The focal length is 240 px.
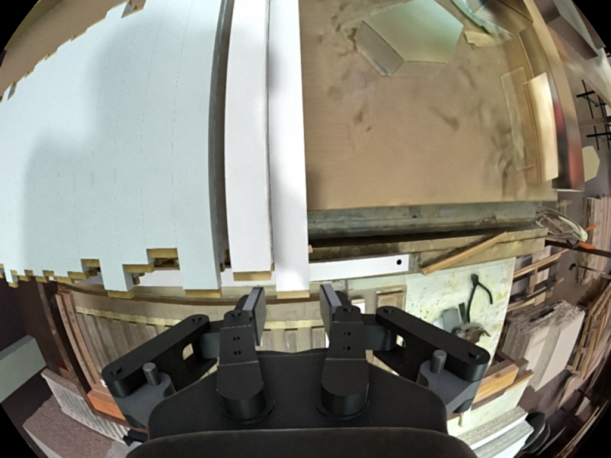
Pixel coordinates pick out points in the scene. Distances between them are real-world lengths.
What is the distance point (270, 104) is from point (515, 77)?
33.9cm

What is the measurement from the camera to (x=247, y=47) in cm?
12.0

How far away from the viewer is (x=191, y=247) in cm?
13.4

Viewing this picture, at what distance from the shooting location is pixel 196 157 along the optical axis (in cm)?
12.8

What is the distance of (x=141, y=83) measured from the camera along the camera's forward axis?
118mm

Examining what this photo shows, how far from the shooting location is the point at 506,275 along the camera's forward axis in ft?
1.448

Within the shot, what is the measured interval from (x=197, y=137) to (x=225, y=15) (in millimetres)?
109

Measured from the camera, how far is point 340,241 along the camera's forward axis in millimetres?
358

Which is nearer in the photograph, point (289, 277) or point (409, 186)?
point (289, 277)

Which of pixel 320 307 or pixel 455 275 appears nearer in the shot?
pixel 320 307

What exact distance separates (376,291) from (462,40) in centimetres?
40.4

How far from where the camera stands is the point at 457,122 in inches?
7.82

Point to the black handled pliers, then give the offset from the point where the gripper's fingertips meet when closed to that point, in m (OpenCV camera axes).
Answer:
(475, 276), offset (0.370, 0.055, 0.276)

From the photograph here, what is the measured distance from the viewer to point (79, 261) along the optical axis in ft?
0.425

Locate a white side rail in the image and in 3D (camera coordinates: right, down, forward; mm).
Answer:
(359,270), at (68, 52, 295)

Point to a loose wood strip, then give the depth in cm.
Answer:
(465, 253), 31.9 cm

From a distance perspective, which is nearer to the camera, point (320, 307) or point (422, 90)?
point (320, 307)

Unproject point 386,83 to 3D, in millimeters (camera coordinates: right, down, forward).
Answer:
(77, -137, 191)

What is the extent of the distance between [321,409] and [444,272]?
0.468 meters

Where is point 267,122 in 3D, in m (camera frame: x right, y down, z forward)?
(-0.025, -0.069, 0.145)

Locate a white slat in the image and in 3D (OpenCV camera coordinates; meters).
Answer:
(286,136), at (-0.012, -0.059, 0.147)
